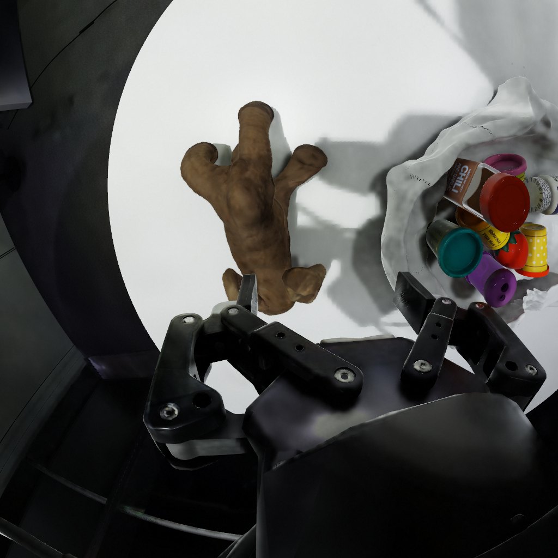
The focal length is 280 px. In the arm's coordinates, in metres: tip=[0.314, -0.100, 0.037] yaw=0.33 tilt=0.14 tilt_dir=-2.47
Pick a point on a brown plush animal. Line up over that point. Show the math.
Brown plush animal: at (252, 225)
Where the gripper would land: (319, 220)
Error right in the image ≈ -0.049 m
Error up in the image ≈ 0.026 m
Image right, in the arm's axes = (cos(yaw), sin(yaw)) = (cos(0.33), sin(0.33)) = (0.946, 0.324)
Image up, in the arm's axes = (-sin(yaw), cos(yaw)) = (-0.324, 0.946)
Move = error right · image right + error up · image up = -0.049 · (0.946, 0.324) + 0.026 · (-0.324, 0.946) = (-0.055, 0.009) m
Target = tip + move = (0.314, -0.100) + (-0.055, 0.009) = (0.259, -0.091) m
Distance to move = √((-0.055)² + 0.009²) = 0.056 m
Lined up before moving (within 0.02 m)? 0.056 ≥ 0.02, so no
